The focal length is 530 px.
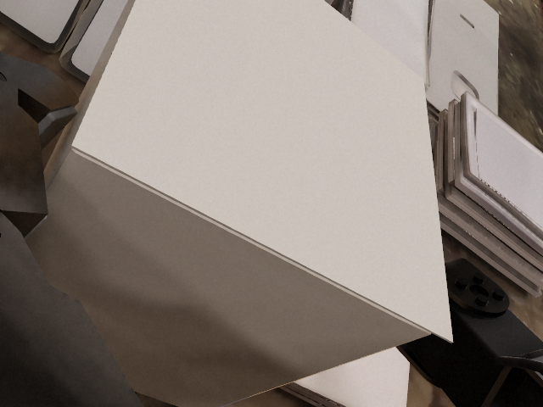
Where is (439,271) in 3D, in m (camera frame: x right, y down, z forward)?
(0.053, 0.022, 0.168)

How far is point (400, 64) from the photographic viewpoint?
0.717 ft

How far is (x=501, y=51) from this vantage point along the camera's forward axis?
2.471 ft

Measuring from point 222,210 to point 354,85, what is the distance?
0.09m

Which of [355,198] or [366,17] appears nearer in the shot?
[355,198]

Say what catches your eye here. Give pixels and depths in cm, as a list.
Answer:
- white slab [494, 165]: 42.5 cm

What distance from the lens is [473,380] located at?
164 mm

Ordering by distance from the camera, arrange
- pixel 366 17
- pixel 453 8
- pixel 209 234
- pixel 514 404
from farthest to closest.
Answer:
1. pixel 453 8
2. pixel 366 17
3. pixel 514 404
4. pixel 209 234

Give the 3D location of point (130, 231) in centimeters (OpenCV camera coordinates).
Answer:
(-3.6, 0.7, 13.5)

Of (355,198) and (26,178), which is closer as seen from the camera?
(26,178)

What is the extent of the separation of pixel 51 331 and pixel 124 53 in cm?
7.8

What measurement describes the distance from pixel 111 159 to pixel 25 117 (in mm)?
27

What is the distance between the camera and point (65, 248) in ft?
0.48

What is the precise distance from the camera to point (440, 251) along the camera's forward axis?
0.17m

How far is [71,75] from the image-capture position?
0.997ft

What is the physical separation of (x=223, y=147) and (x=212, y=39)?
1.48 inches

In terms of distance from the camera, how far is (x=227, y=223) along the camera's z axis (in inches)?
5.00

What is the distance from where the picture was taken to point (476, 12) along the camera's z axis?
653 mm
